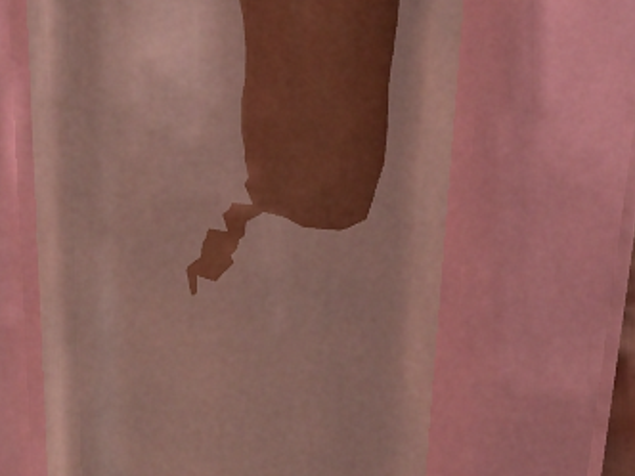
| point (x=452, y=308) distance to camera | 70 millimeters |
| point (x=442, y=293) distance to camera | 71 millimeters |
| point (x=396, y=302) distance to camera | 80 millimeters |
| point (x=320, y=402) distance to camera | 83 millimeters |
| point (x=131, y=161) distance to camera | 76 millimeters |
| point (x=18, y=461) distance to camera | 69 millimeters |
